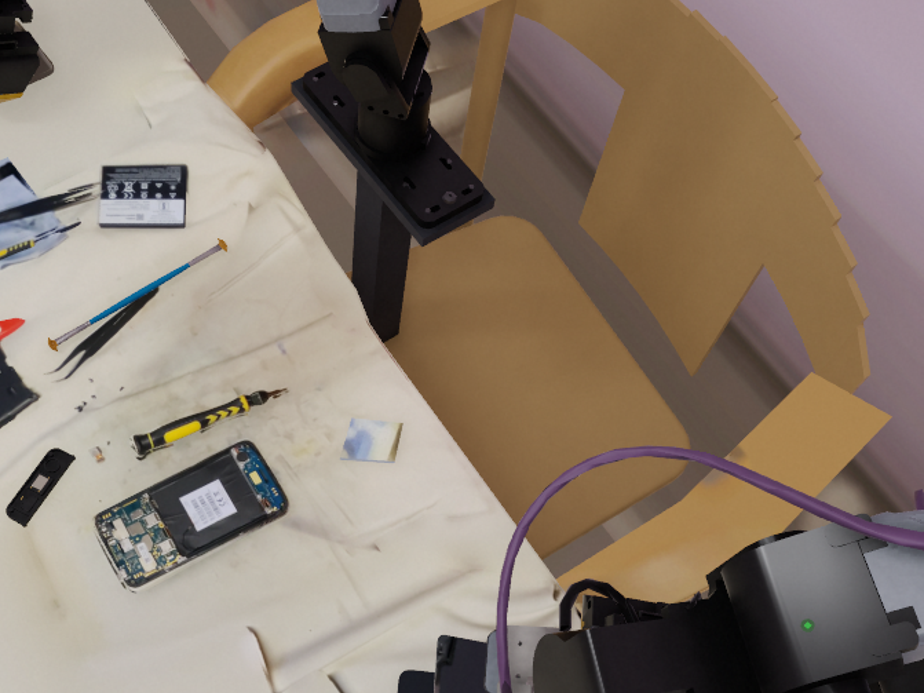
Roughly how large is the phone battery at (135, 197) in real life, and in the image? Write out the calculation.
Actual size ~ 7.3 cm
Endpoints: (100, 197), (185, 197)
Size in pixels = 185 - 100 = 85 px
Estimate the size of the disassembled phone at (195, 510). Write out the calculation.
Actual size ~ 13.8 cm
Endpoints: (111, 557), (271, 470)
Size in pixels = sqrt((271 - 111)**2 + (557 - 470)**2) = 182 px
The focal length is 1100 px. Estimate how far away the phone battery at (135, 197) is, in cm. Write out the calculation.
Depth = focal length * actual size / size in pixels = 1100 * 7.3 / 85 = 94.5 cm
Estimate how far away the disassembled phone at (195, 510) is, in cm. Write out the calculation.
Depth = focal length * actual size / size in pixels = 1100 * 13.8 / 182 = 83.4 cm
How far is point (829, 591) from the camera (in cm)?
49.7
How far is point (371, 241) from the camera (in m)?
1.116
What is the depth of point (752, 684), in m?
0.539
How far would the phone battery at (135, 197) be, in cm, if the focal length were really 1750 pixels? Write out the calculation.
Depth = focal length * actual size / size in pixels = 1750 * 7.3 / 85 = 150.3 cm
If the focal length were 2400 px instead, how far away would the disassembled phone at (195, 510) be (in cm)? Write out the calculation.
Depth = focal length * actual size / size in pixels = 2400 * 13.8 / 182 = 182.0 cm
